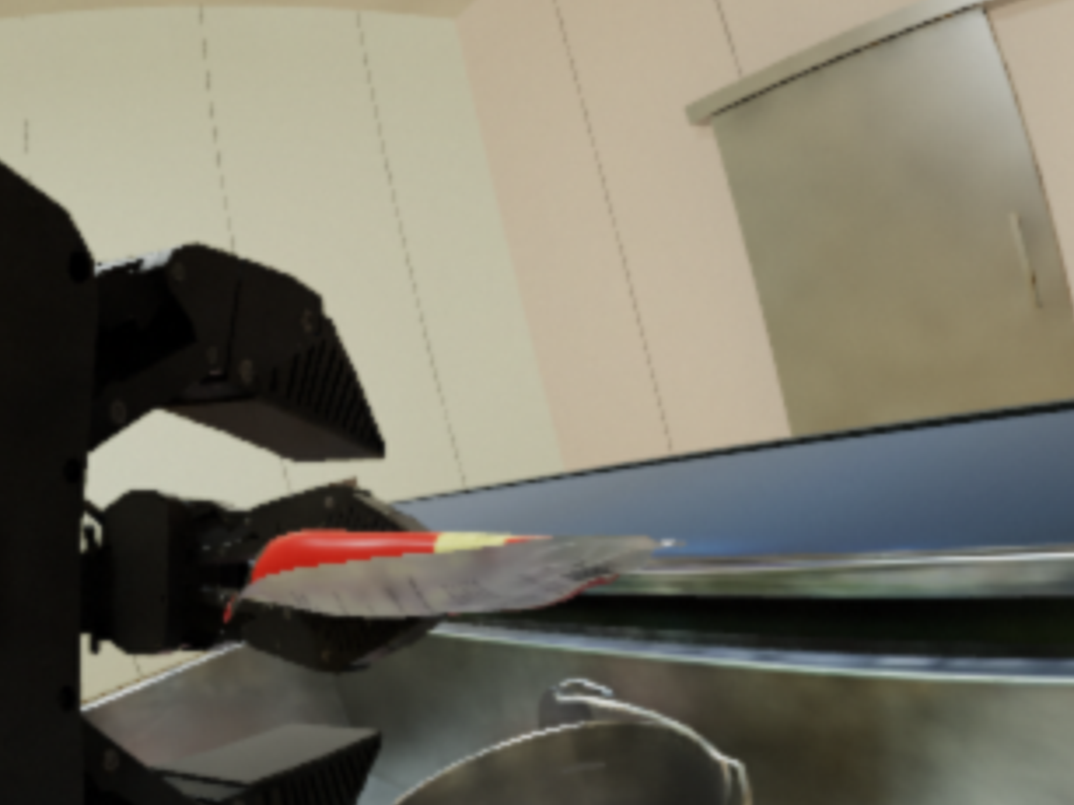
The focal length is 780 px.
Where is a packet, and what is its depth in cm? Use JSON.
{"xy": [369, 586], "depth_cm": 24.9}
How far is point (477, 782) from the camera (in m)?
0.490
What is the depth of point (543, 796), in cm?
50.5
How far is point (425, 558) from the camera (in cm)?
23.9
